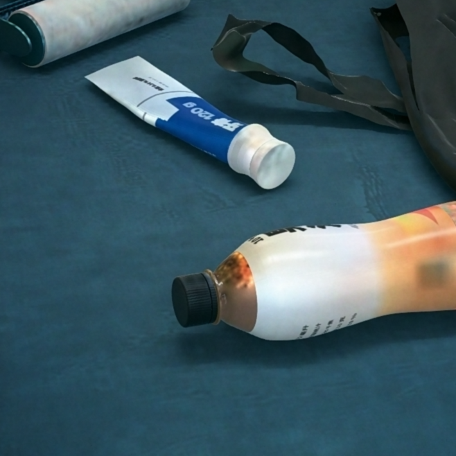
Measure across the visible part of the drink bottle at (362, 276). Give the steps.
True size ≈ 5.7 cm
Endpoints: (354, 224), (369, 319)
Apparent size = √((369 - 354)² + (319 - 224)²) = 96 px
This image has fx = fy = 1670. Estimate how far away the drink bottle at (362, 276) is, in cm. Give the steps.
Depth = focal length × true size / apparent size = 1670 × 5.7 / 96 = 99.2 cm
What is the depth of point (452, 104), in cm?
120.4
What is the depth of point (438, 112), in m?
1.19
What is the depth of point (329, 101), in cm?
121.6
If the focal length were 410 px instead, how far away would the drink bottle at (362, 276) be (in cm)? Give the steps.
Depth = focal length × true size / apparent size = 410 × 5.7 / 96 = 24.3 cm
